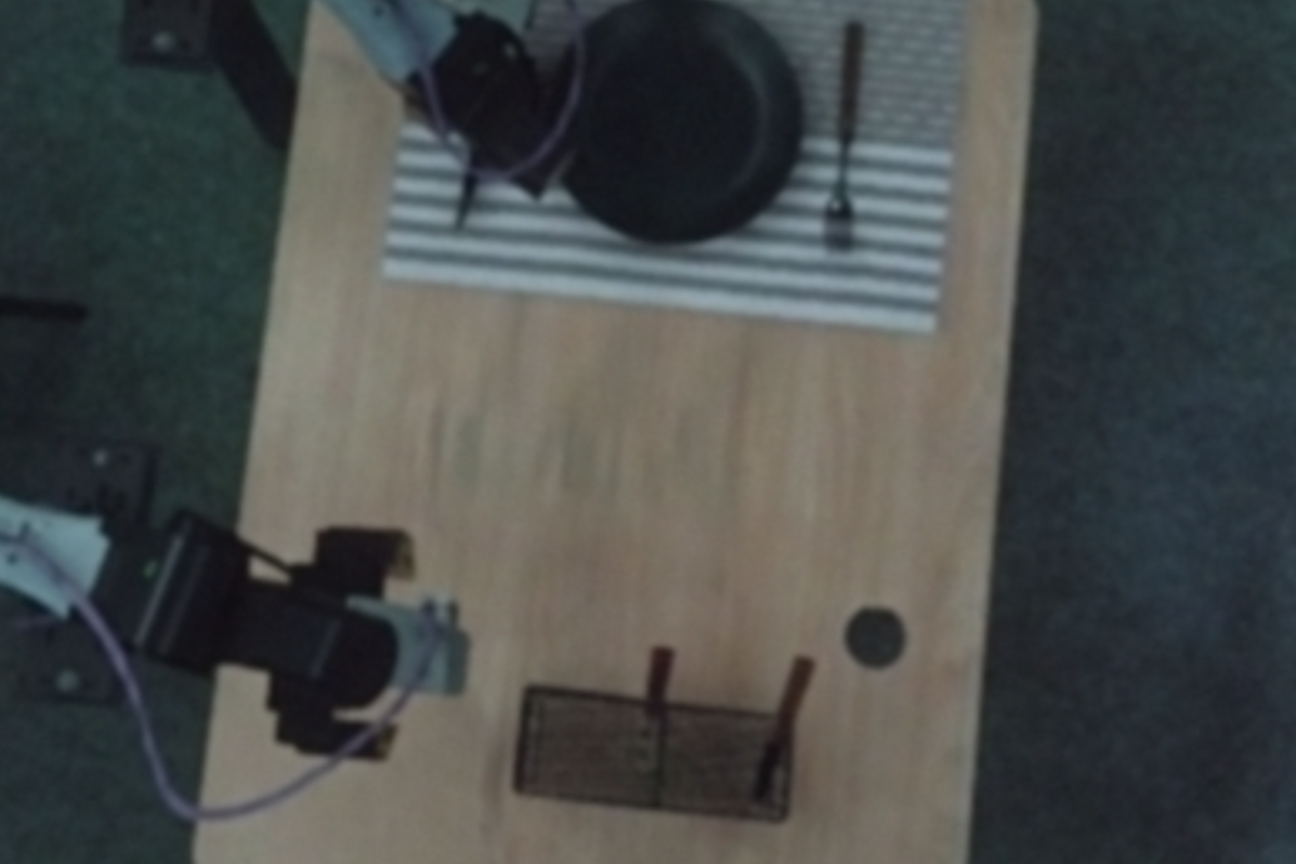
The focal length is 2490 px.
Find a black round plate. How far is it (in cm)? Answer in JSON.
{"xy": [698, 128], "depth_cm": 202.7}
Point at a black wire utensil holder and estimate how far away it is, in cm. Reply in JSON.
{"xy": [788, 771], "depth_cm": 181.6}
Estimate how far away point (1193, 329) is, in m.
2.612
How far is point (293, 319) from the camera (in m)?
2.014
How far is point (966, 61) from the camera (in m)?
2.048
